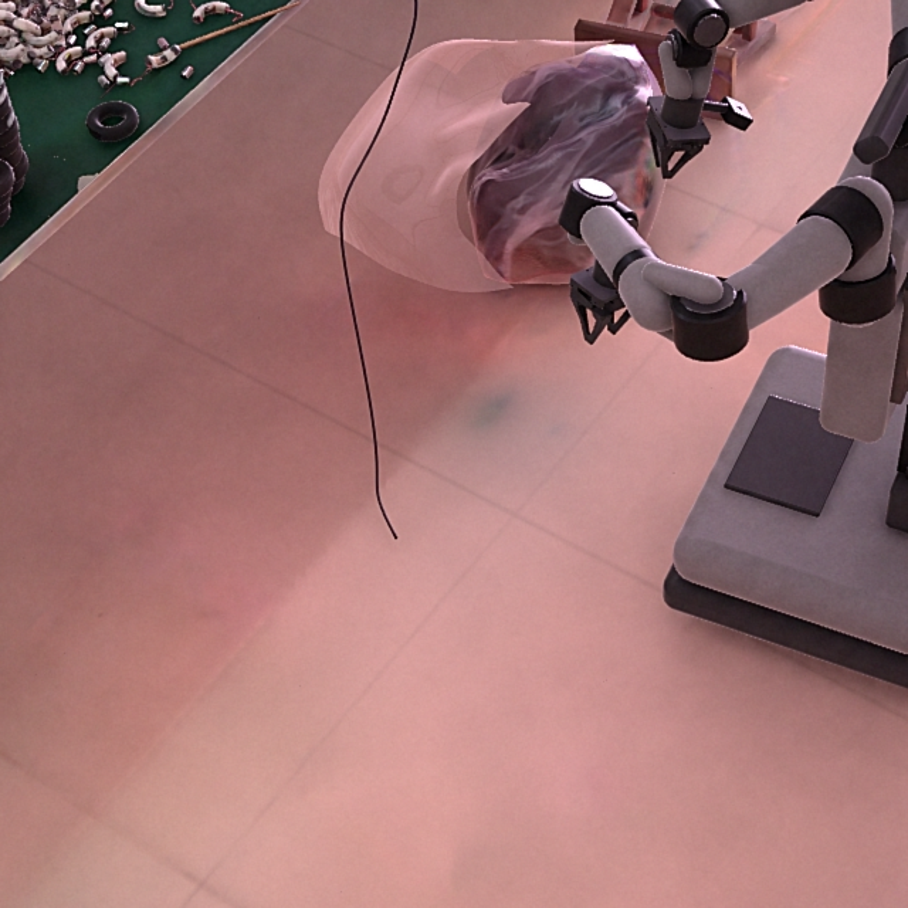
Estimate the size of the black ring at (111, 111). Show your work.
True size ≈ 7.1 cm
Opposite edges: (86, 121), (138, 121)
Size in pixels = 138 - 86 = 52 px
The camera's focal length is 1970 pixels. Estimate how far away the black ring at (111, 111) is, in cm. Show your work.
Distance = focal length · true size / size in pixels = 1970 · 7.1 / 52 = 269.0 cm
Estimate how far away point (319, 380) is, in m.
3.423
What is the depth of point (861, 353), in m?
2.642
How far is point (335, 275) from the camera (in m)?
3.589
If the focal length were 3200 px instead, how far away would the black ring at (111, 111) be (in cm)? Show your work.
Distance = focal length · true size / size in pixels = 3200 · 7.1 / 52 = 436.9 cm
